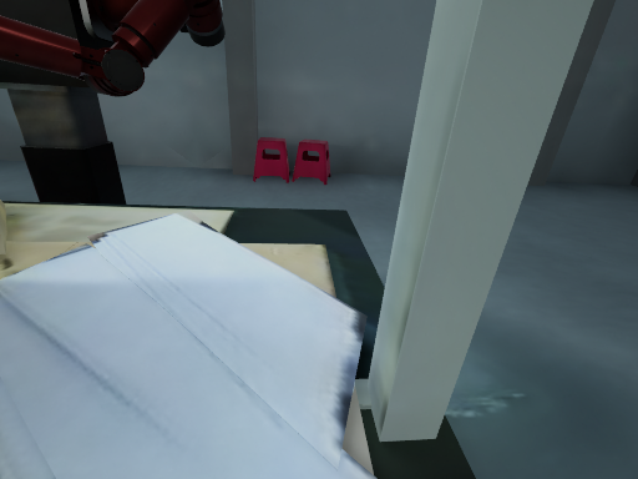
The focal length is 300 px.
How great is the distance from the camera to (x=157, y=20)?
0.640 metres

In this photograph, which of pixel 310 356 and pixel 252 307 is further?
pixel 252 307

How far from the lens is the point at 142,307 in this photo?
0.925 feet

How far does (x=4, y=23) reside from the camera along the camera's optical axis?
46.3cm

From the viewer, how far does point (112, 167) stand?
0.955 meters

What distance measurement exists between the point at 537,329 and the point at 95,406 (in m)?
1.757

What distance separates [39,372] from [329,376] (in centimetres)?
20.6

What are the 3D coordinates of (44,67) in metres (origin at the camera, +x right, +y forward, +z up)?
(-0.473, 0.518, 0.295)

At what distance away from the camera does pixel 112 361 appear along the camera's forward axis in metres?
0.225

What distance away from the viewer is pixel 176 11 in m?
0.663

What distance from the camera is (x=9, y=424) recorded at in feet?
0.597

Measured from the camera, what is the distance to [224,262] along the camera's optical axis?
0.360m

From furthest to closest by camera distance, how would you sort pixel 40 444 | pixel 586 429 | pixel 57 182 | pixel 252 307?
pixel 586 429, pixel 57 182, pixel 252 307, pixel 40 444

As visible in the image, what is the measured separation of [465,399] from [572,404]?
1.278 ft

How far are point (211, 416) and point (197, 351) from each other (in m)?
0.060

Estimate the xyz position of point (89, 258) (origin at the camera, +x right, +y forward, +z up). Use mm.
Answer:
(-270, 354, -23)

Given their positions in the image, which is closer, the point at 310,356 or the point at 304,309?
the point at 310,356
